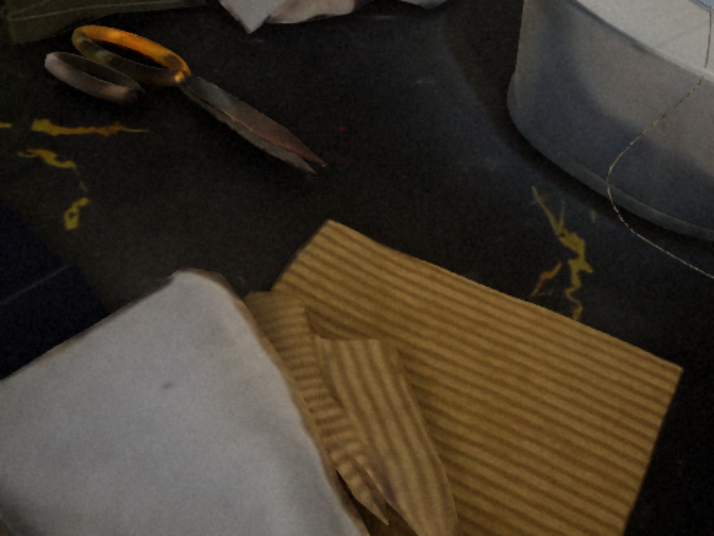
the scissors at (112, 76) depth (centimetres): 43
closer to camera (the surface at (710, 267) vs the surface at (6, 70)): surface at (710, 267)
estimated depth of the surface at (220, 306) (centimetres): 31
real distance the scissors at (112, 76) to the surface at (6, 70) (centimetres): 6
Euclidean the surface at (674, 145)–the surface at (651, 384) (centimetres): 10
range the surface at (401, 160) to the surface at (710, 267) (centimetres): 15
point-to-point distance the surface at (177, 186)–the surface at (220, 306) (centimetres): 11
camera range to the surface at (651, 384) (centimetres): 33
